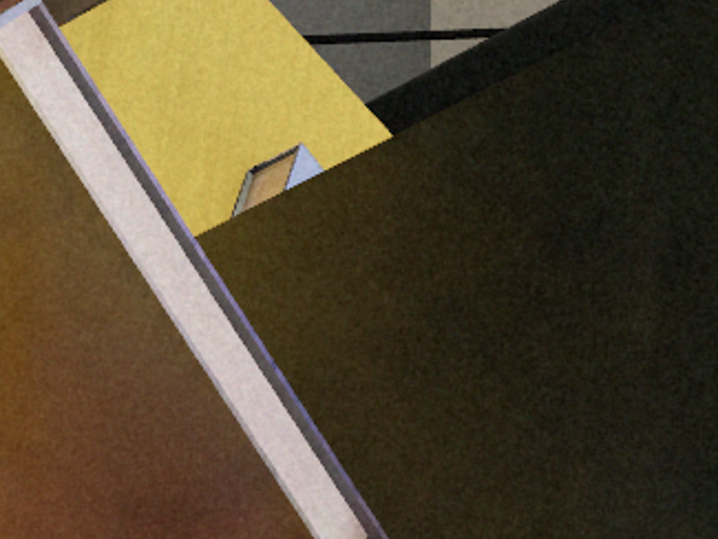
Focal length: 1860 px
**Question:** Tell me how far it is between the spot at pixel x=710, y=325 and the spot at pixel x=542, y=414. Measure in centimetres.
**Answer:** 5.0

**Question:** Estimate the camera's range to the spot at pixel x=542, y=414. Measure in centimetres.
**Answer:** 48.3

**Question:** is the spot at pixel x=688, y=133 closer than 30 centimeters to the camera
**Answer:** No

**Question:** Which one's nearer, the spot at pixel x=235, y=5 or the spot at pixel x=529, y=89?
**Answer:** spot at pixel x=529, y=89

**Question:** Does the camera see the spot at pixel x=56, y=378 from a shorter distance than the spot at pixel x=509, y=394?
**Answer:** Yes

